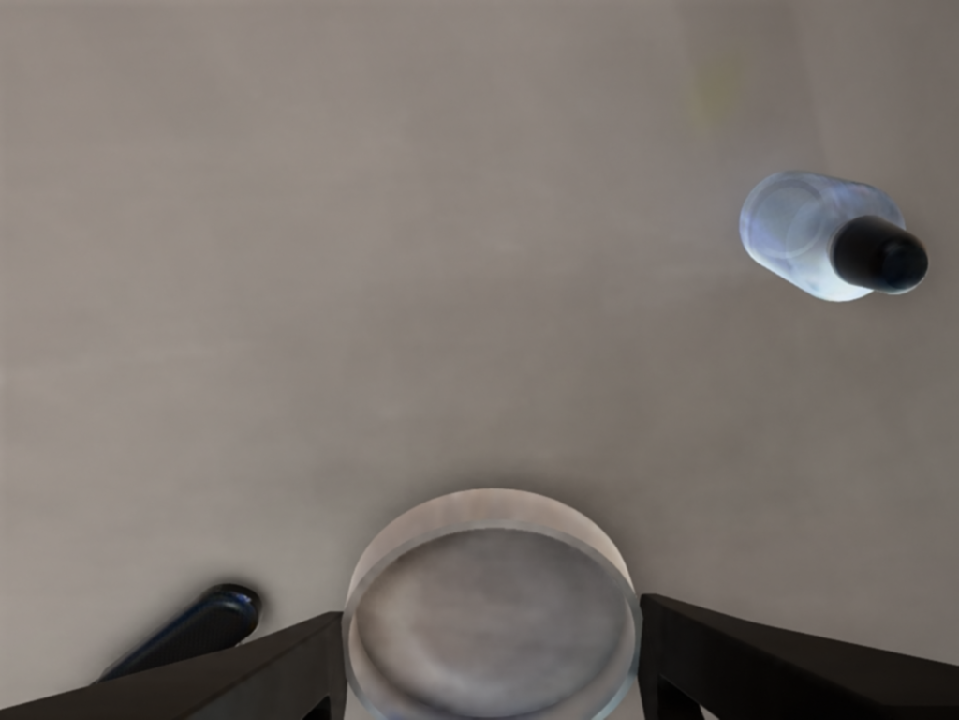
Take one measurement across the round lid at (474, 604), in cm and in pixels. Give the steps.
True size ~ 4.4 cm
Edge pixels: (345, 604), (638, 604)
Size in the image = 638 - 345 = 293 px
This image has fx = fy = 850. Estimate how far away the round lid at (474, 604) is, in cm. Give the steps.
Distance = focal length * true size / size in the image = 850 * 4.4 / 293 = 12.8 cm
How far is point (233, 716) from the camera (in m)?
0.080
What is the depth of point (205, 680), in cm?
8.2
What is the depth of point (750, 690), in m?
0.084
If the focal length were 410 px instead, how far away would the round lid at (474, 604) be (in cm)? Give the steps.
Distance = focal length * true size / size in the image = 410 * 4.4 / 293 = 6.2 cm
